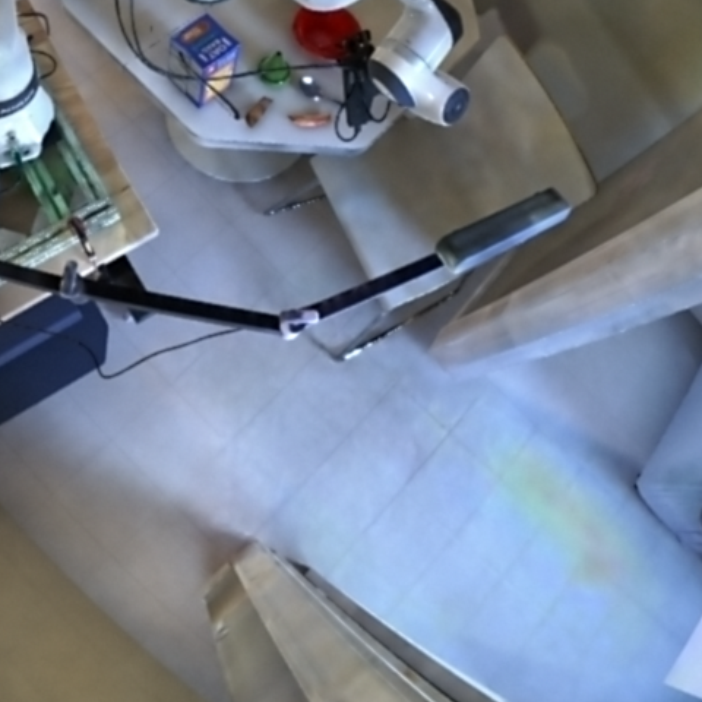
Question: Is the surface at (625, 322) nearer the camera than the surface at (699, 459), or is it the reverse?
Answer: The surface at (625, 322)

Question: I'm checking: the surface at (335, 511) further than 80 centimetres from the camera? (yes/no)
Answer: Yes

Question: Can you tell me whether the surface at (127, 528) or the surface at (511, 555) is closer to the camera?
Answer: The surface at (127, 528)

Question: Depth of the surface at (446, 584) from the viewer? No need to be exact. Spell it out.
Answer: One hundred eighty-five centimetres

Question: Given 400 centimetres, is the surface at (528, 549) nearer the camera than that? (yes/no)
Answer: Yes

